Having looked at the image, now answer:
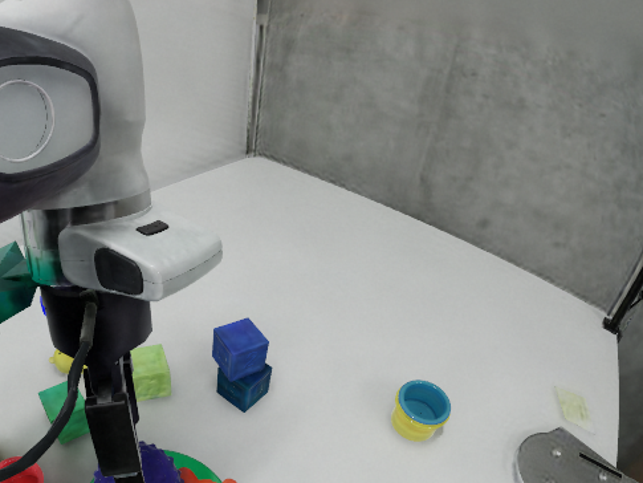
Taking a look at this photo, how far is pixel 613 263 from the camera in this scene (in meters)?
0.95

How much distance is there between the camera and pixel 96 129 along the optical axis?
18.0 cm

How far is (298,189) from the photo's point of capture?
1245 millimetres

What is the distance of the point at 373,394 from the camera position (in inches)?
25.17

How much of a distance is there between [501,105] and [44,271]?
1.04 meters

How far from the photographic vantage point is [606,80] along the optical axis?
0.82m

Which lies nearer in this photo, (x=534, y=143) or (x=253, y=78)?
(x=534, y=143)

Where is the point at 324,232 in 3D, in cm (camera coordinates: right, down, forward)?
(0.6, -2.0, 104.7)

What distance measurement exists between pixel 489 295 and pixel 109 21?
0.93 meters

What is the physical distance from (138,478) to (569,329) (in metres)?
0.95

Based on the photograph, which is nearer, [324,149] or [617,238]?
[617,238]

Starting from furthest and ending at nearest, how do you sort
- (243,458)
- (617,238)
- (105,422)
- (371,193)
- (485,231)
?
(371,193)
(485,231)
(617,238)
(243,458)
(105,422)

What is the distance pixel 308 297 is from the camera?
32.19 inches

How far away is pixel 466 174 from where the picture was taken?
109.6 centimetres

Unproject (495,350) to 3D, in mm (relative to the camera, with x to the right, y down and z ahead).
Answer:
(339, 200, 784)

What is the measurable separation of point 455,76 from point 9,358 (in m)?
1.11

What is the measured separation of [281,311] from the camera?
0.77m
